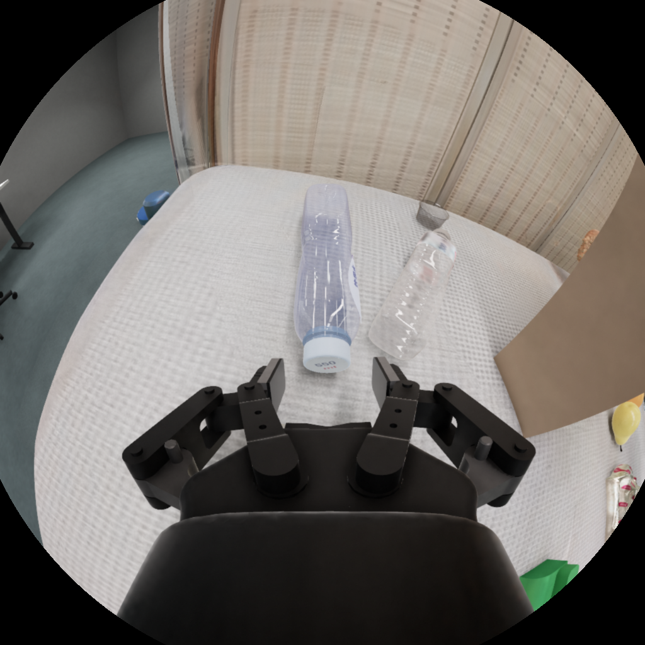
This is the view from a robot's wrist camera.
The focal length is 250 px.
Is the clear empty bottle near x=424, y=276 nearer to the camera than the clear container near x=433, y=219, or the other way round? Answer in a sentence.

Comparing how far the clear container near x=433, y=219 and the clear empty bottle near x=424, y=276 are from the camera, the nearer is the clear empty bottle.

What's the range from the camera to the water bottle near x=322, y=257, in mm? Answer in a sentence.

Seen from the camera, the water bottle near x=322, y=257 lies at a depth of 206 millimetres.

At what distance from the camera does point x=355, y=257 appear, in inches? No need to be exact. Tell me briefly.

Along the camera's viewing axis, point x=355, y=257 is 12 inches out.

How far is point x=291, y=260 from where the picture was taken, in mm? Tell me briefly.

Point x=291, y=260 appears at a camera distance of 277 millimetres.

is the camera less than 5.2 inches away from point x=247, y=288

no

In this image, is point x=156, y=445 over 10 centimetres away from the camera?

no

